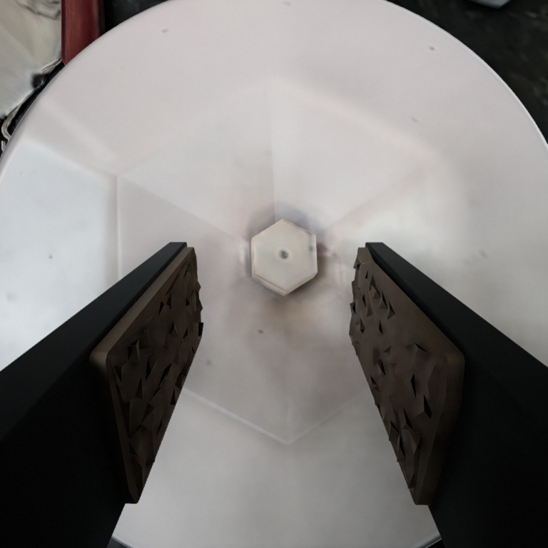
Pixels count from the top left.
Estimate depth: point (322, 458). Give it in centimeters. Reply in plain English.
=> Looking through the camera, point (322, 458) is about 10.9 centimeters away.
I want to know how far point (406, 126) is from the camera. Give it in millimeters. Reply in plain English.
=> The z-distance from the camera to point (406, 126) is 118 millimeters.
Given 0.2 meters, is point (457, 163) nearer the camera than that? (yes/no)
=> Yes.
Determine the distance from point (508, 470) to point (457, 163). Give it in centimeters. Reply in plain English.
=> Measured point to point, point (508, 470) and point (457, 163) are 11.3 centimeters apart.
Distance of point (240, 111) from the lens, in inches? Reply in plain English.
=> The depth of point (240, 111) is 4.6 inches.
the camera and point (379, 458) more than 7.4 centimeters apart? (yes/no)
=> Yes.
